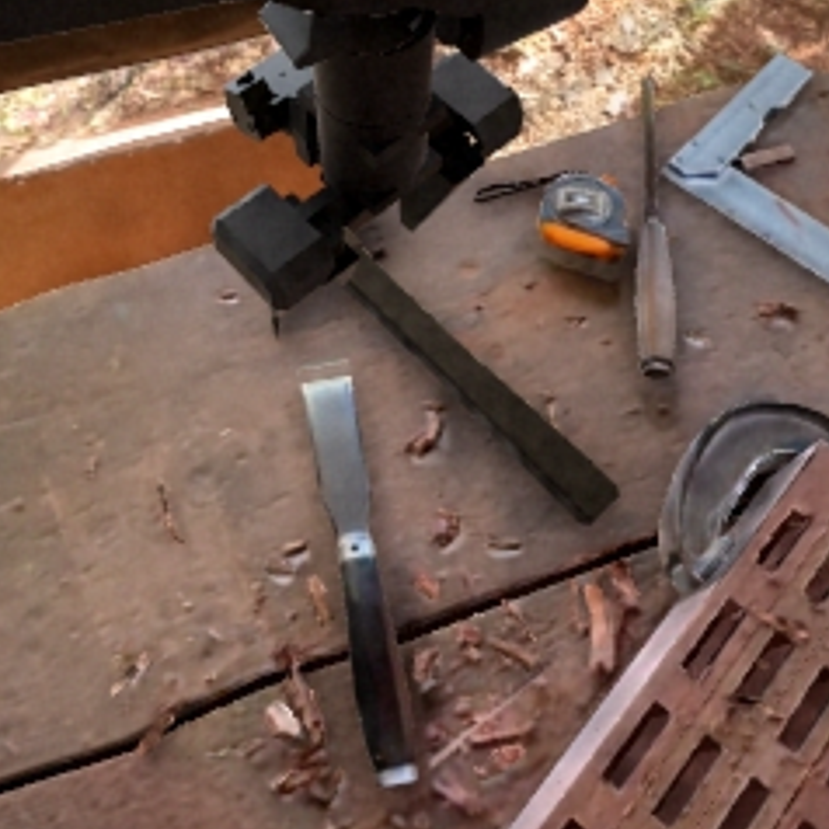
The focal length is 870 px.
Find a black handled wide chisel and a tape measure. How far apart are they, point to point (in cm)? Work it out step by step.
Black handled wide chisel: pixel (353, 492), depth ≈ 54.3 cm
Tape measure: pixel (566, 217), depth ≈ 60.3 cm
Offset across the image ≈ 23.2 cm
Depth offset = 60.3 − 54.3 = 6.0 cm
Distance = √(offset across the image² + depth offset²) = √(23.2² + 6.0²) = 24.0 cm
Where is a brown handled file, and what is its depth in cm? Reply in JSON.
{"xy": [653, 235], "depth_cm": 61.4}
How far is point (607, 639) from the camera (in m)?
0.502
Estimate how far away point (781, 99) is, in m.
0.671
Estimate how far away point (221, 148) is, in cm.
118.7
